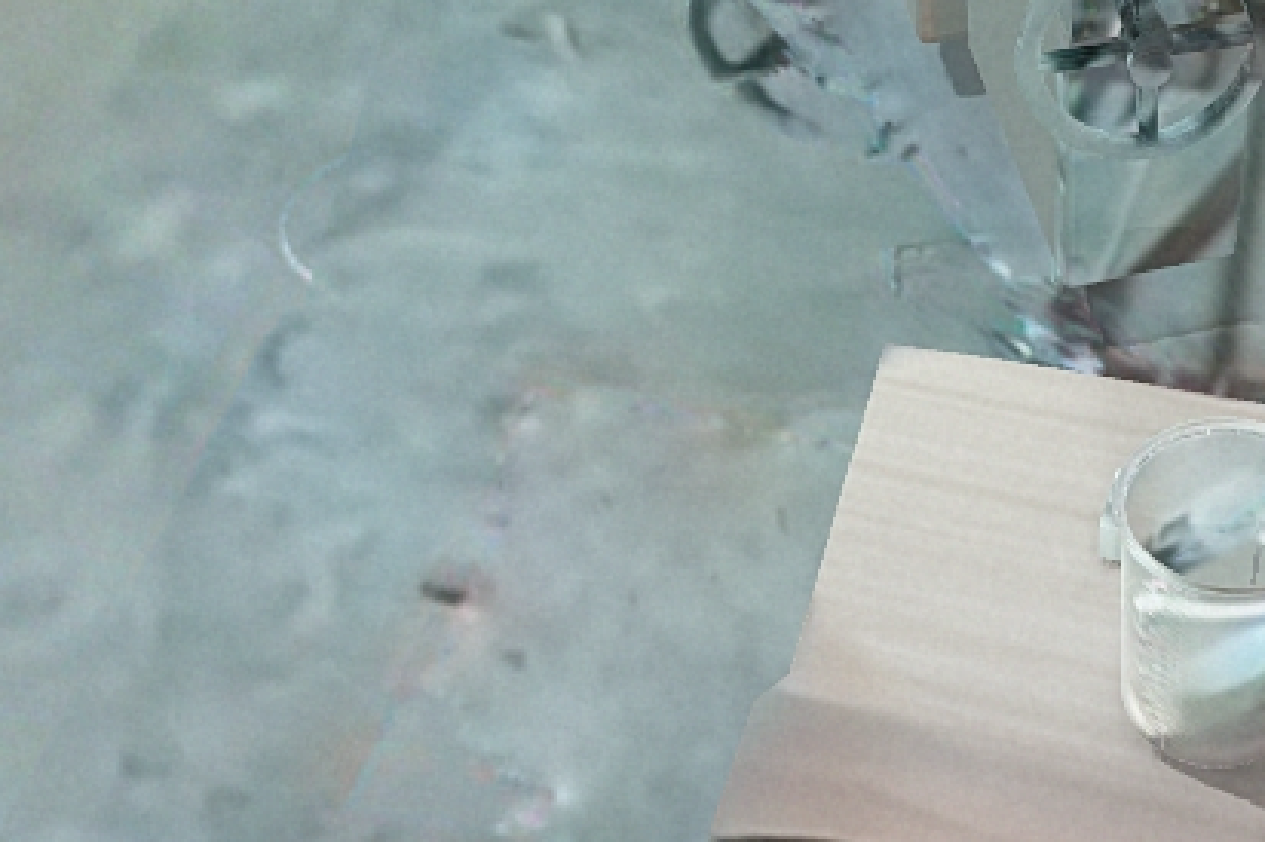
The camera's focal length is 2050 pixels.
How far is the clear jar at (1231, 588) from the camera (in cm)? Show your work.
Physical span ≈ 18.1 cm
Edges: (1231, 416), (1231, 764)
Span in the image = 764 - 416 = 348 px
Distance = focal length × physical span / span in the image = 2050 × 18.1 / 348 = 106.6 cm
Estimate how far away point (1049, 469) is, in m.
1.212
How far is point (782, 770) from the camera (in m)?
1.073
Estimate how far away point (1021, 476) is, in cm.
121.0
